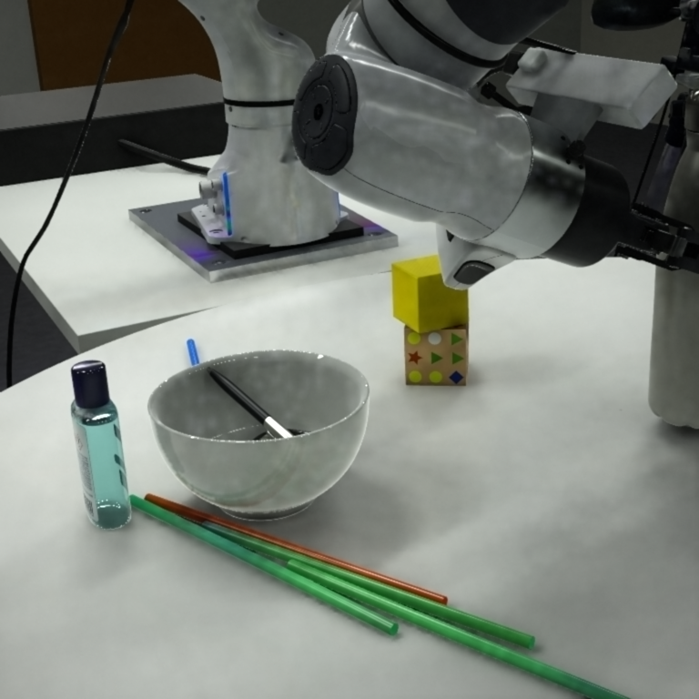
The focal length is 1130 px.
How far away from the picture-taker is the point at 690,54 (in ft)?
4.749

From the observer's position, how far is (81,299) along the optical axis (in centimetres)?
125.5

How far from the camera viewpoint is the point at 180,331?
3.735ft

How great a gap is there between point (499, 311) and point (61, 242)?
628mm

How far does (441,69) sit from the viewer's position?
2.308 ft

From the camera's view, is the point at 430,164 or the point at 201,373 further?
the point at 201,373

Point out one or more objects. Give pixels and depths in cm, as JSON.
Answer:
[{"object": "yellow cube", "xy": [437, 309], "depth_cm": 95.5}, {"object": "wooden puzzle cube", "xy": [447, 345], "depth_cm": 97.0}, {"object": "green stick", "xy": [479, 643], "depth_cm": 63.7}, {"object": "orange stick", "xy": [406, 587], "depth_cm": 69.0}, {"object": "clear teal sanitizer bottle", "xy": [106, 470], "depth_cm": 76.4}]

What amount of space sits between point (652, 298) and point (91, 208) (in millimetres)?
842

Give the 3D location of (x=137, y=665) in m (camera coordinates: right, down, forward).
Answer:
(-0.121, 0.180, 0.642)

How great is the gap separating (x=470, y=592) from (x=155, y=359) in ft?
1.573

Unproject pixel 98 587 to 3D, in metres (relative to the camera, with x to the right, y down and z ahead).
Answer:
(-0.160, 0.152, 0.718)

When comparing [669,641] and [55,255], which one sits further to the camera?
[55,255]

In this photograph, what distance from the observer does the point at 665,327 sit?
84.5cm

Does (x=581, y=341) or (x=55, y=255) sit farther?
(x=55, y=255)

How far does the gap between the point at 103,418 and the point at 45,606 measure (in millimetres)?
128

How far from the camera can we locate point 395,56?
705 mm

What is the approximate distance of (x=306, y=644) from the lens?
654 millimetres

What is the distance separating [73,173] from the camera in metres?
1.829
